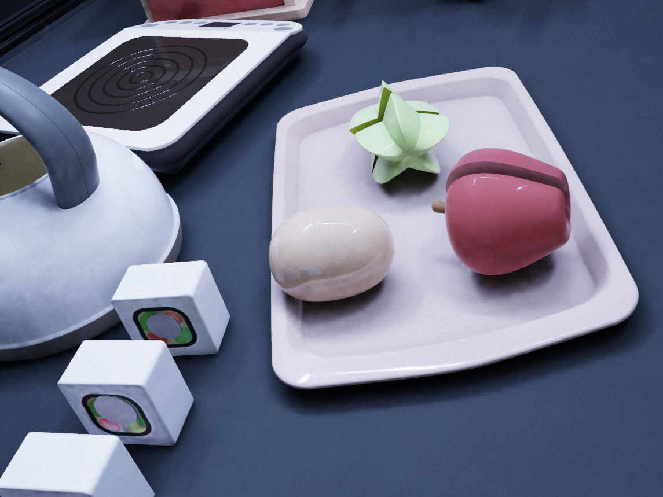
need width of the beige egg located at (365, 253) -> 5.4 cm
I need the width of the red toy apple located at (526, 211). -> 5.4 cm
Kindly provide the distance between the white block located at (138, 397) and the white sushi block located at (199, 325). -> 4.6 cm
